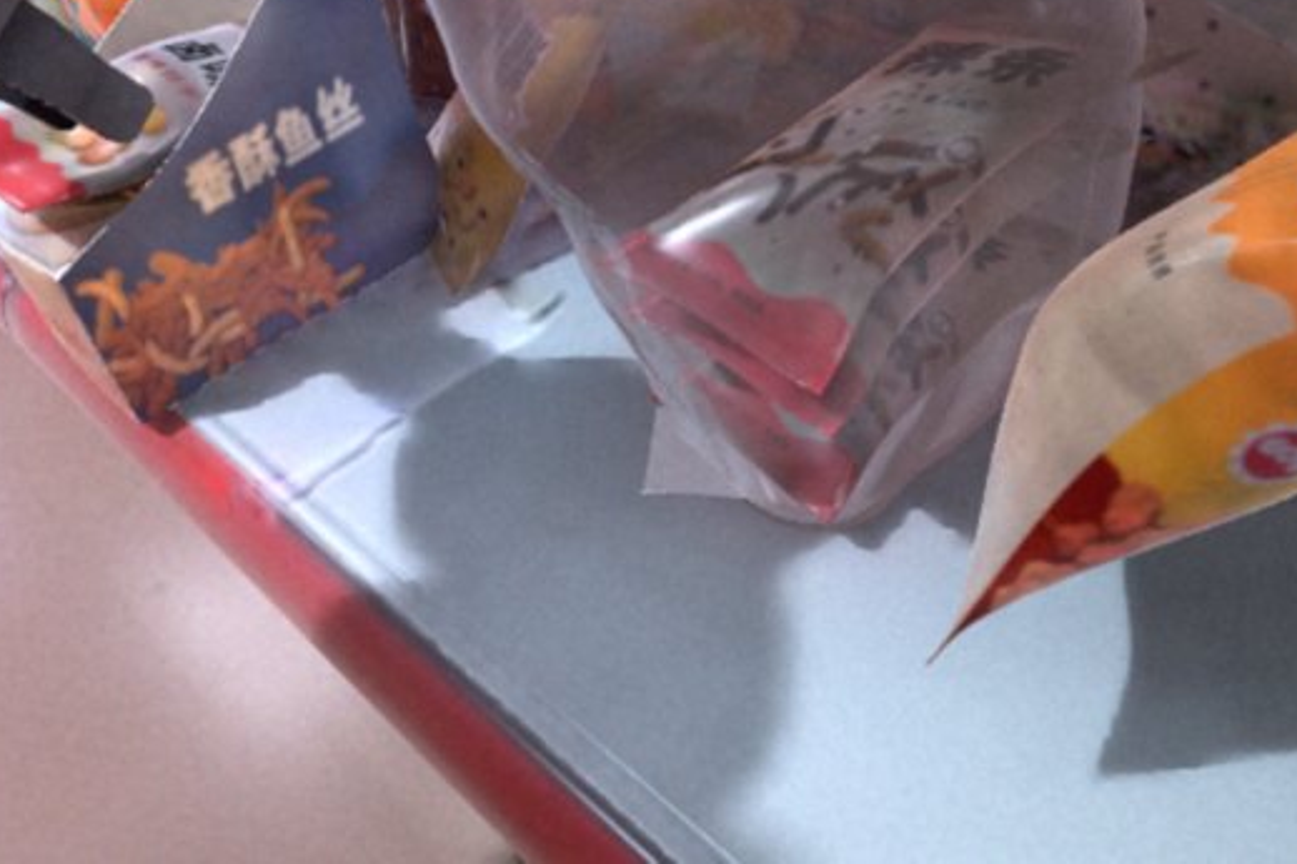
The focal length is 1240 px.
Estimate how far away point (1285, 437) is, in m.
0.246
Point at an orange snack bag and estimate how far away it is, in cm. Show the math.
Position in the image: (1148, 444)
Edge pixels: (1089, 255), (1239, 515)
Apparent span = sqrt((1239 - 1089)^2 + (515 - 255)^2) = 300 px
Real span: about 6.4 cm
Distance = focal length * real span / apparent span = 1240 * 6.4 / 300 = 26.5 cm
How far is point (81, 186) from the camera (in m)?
0.479
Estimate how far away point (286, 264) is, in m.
0.535
